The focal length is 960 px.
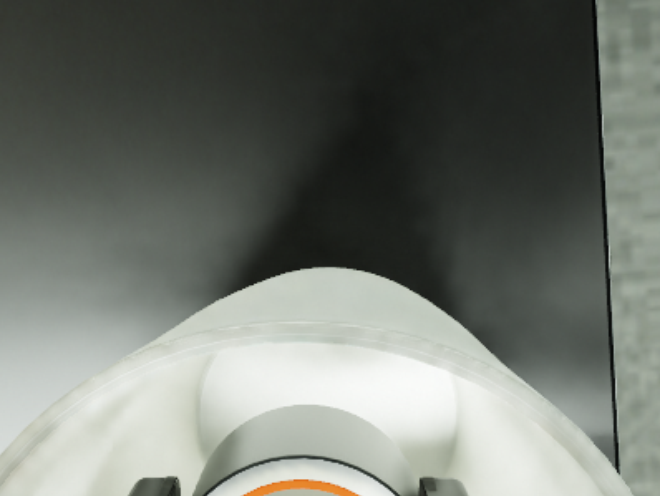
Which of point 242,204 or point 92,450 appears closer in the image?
point 92,450

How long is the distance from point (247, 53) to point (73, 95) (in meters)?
0.039

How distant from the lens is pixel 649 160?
0.929 metres

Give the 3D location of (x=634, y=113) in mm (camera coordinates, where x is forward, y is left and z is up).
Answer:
(924, -294, 130)

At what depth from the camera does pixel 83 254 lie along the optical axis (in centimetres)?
21.3

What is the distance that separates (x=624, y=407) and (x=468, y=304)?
809 mm

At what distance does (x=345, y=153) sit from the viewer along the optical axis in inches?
8.21

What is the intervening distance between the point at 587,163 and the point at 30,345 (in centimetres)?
13.0

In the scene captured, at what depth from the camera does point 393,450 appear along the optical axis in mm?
145

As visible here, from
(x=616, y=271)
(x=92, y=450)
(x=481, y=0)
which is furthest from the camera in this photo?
(x=616, y=271)

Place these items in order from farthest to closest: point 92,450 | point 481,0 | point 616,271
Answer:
point 616,271, point 481,0, point 92,450

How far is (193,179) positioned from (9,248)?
1.73 inches

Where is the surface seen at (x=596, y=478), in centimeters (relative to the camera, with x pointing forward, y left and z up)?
(10.7, -3.0, -2.6)

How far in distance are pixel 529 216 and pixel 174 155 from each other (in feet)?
0.259

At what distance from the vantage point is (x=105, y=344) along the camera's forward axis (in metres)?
0.216

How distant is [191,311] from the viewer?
8.43 inches

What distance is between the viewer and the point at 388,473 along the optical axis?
0.131 m

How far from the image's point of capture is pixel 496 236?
0.210 m

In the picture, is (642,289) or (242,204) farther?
(642,289)

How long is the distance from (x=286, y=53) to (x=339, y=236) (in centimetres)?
4.1

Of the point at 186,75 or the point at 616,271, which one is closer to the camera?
the point at 186,75

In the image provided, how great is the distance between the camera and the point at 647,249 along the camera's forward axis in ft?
3.087

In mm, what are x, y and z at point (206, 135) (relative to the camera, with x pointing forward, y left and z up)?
(209, 27, 25)
